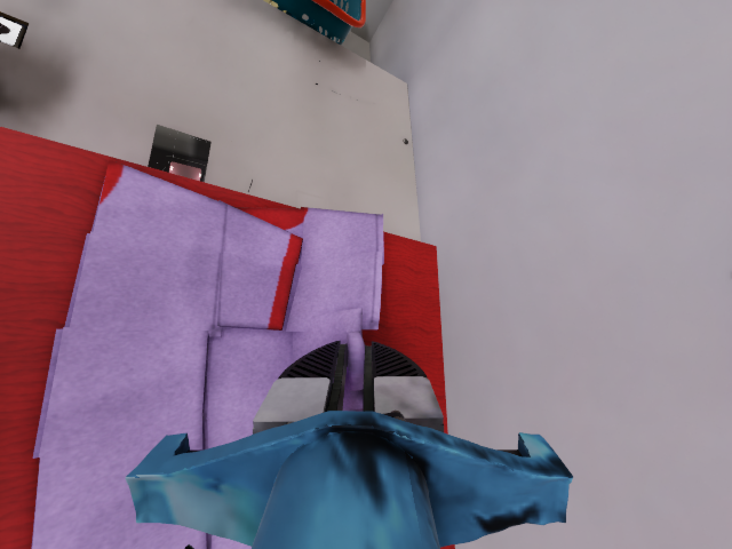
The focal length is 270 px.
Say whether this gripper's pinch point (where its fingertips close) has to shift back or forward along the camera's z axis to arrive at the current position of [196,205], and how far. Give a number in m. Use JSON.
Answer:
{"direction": "forward", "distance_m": 0.030}

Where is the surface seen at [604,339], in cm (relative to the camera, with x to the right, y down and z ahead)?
(24.7, 6.7, 28.2)

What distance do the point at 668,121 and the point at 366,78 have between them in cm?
50.1

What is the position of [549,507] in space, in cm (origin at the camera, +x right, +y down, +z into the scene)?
(6.9, 8.8, 10.3)

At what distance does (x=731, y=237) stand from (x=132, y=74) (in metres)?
0.643

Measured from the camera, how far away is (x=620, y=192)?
283 mm

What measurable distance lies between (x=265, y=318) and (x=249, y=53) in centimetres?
45.1

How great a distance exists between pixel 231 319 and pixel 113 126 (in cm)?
29.3

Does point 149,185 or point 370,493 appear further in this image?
point 149,185

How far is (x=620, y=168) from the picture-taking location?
285 millimetres

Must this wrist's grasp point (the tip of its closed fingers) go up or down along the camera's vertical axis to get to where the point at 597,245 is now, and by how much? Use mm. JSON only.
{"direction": "up", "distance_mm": 93}

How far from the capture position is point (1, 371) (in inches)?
6.77

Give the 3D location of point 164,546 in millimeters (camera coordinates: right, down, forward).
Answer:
(-137, 185, 185)

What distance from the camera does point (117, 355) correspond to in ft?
0.638

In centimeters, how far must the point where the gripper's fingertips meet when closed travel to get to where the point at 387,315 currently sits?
12.5

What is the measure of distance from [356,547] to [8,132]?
13.25 inches

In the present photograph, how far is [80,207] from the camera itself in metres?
0.210

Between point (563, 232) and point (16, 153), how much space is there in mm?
508

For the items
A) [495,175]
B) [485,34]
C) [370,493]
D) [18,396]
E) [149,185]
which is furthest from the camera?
[485,34]

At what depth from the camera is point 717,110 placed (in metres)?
0.232

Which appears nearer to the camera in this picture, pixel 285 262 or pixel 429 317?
pixel 285 262

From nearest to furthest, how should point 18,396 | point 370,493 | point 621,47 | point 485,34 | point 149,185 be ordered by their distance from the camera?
point 370,493 → point 18,396 → point 149,185 → point 621,47 → point 485,34

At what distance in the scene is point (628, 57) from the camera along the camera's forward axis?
288 mm

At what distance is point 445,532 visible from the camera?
0.105 metres

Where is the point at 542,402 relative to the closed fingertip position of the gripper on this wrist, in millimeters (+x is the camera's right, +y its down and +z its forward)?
(219, 91, 112)

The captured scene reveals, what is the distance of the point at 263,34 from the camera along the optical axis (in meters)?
0.462

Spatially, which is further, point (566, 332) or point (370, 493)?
point (566, 332)
